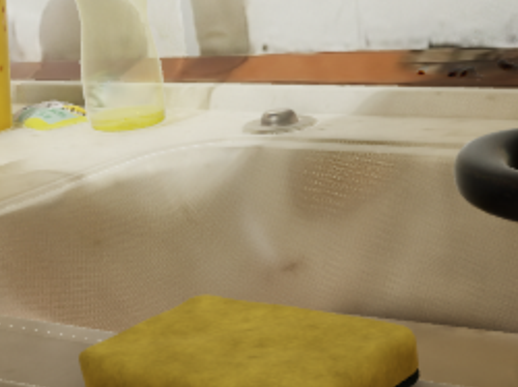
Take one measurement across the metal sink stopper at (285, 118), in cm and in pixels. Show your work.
Real span ≈ 5.1 cm
Opposite edges: (242, 125), (312, 115)
Span in the image = √((312 − 242)² + (125 − 115)²) = 71 px
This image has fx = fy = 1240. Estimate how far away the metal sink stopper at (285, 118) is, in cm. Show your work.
Distance = focal length × real span / span in the image = 1240 × 5.1 / 71 = 89.1 cm
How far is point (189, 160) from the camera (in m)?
0.850
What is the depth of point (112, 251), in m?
0.786
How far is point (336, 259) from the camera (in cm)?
80.9
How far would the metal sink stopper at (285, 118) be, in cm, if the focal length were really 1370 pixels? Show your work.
Distance = focal length × real span / span in the image = 1370 × 5.1 / 71 = 98.4 cm
